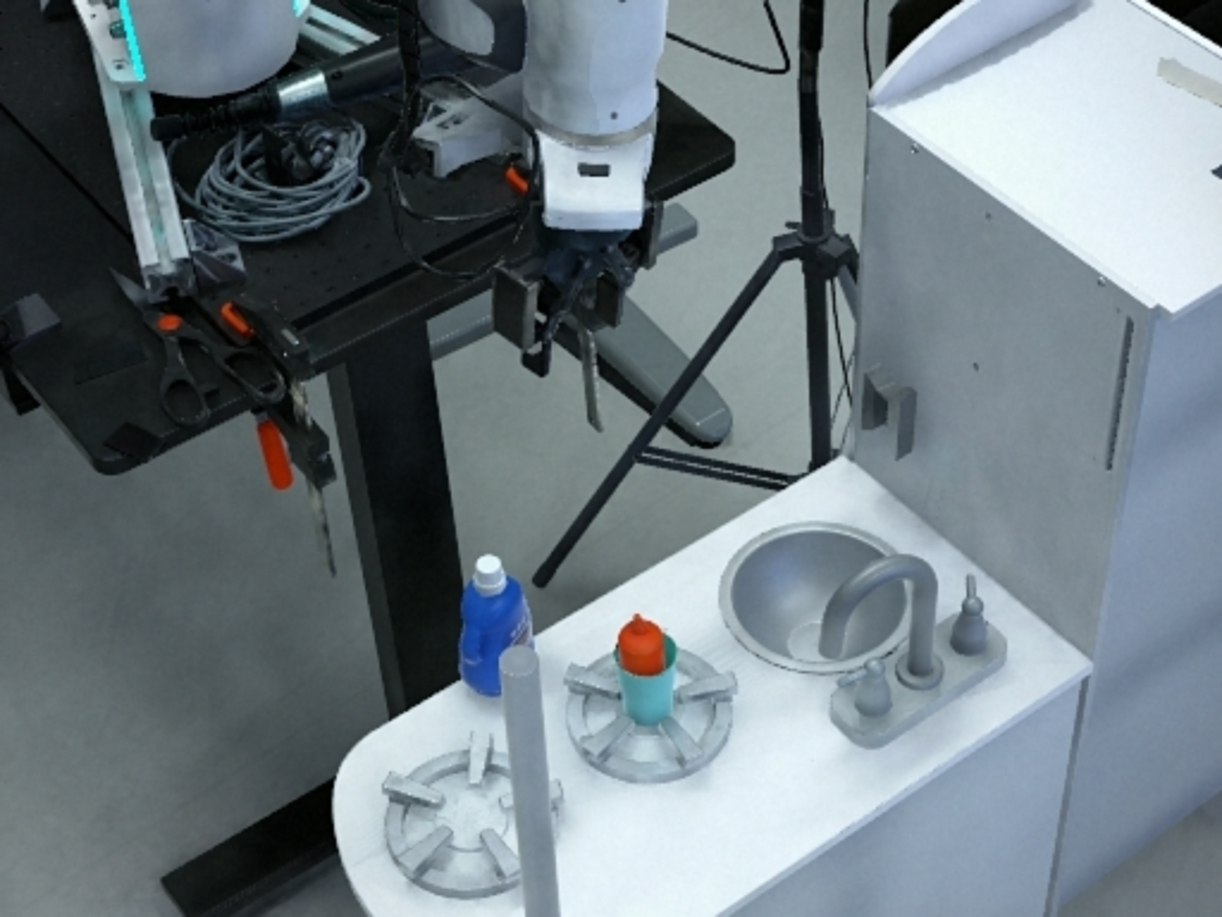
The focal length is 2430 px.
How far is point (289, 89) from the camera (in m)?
1.967
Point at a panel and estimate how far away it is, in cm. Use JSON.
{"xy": [994, 20], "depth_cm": 186.5}
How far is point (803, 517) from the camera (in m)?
2.061
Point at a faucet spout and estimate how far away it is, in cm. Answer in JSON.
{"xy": [922, 667], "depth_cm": 189.7}
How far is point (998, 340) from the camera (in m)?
1.835
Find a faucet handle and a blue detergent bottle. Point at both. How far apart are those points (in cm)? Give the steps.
Faucet handle: pixel (972, 631), depth ≈ 191.1 cm
Blue detergent bottle: pixel (504, 614), depth ≈ 187.6 cm
Gap in the image plane ≈ 36.7 cm
Depth gap = 191.1 - 187.6 = 3.5 cm
Straight-line distance = √(gap in the image plane² + depth gap²) = √(36.7² + 3.5²) = 36.9 cm
